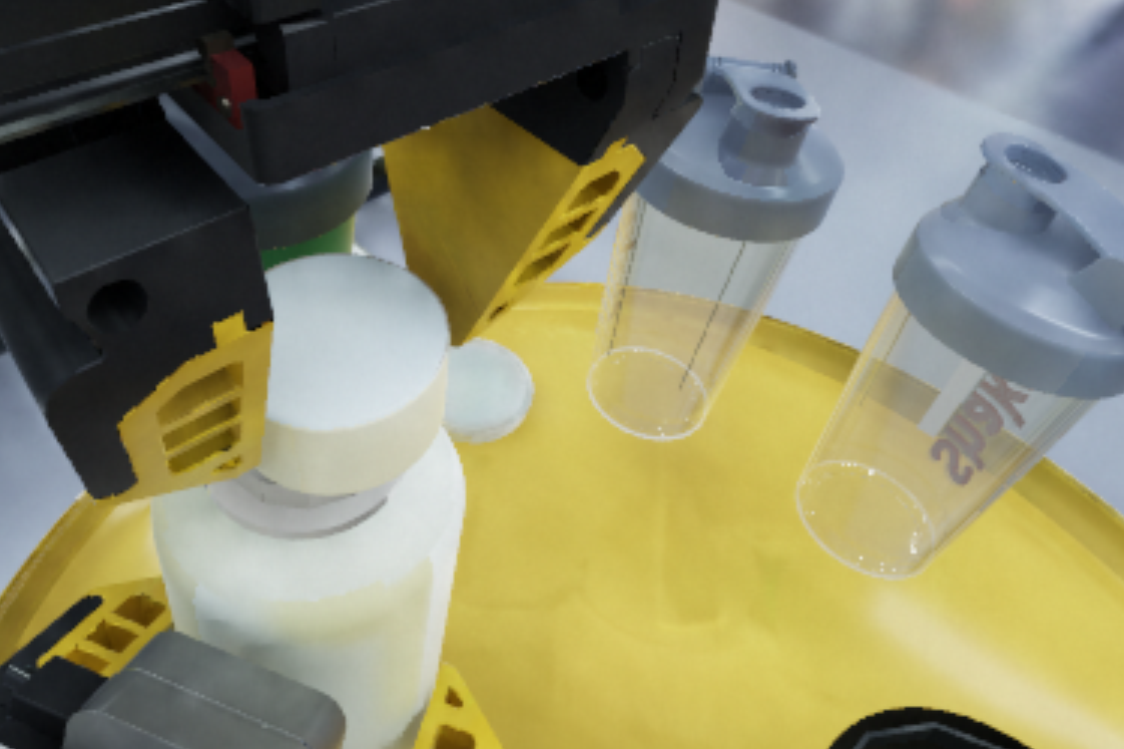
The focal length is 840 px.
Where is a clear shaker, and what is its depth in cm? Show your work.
Location: (668, 371)
Edge pixels: (601, 305), (744, 344)
Span in pixels = √((744 - 601)² + (344 - 305)²) = 148 px
True span ≈ 7.3 cm
Depth = focal length · true span / span in pixels = 840 · 7.3 / 148 = 41.4 cm
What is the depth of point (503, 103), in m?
0.129
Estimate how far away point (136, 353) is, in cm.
8.6
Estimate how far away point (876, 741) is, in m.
0.225
